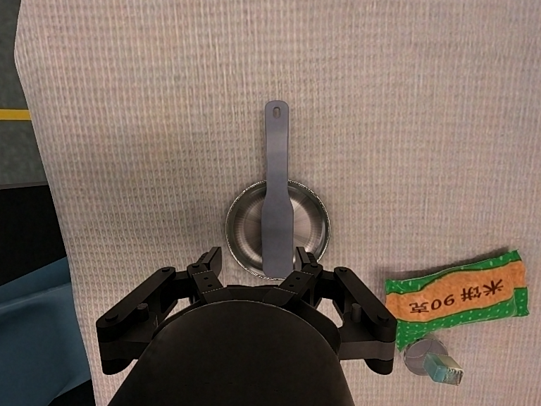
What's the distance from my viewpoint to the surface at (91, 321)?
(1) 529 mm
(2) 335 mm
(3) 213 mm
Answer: 2
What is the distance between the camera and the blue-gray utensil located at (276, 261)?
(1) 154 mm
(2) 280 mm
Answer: 2
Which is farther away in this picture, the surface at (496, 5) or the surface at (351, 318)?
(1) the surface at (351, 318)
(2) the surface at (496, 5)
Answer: 2
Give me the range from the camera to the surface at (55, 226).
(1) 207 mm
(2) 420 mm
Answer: 2
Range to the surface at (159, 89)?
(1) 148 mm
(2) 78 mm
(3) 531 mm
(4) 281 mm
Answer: 4
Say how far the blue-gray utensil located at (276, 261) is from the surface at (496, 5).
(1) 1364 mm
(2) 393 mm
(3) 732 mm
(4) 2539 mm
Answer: 2
